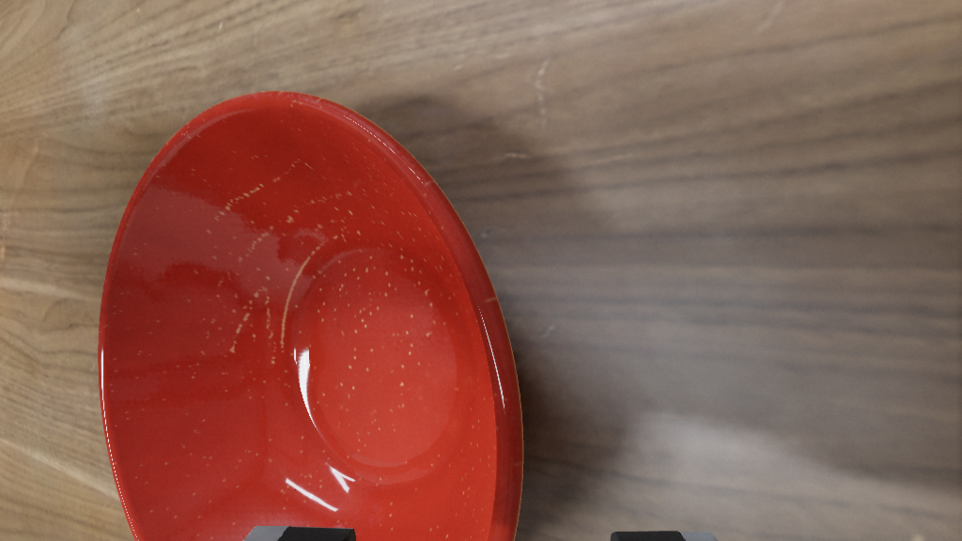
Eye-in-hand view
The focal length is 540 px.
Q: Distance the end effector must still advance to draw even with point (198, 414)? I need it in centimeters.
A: 11.2cm
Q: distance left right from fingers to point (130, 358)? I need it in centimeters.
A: left: 12.3cm
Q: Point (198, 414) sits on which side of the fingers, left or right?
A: left
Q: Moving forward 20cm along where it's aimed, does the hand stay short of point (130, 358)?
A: no
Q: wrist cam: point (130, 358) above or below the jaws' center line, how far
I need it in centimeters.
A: up: 1.3cm
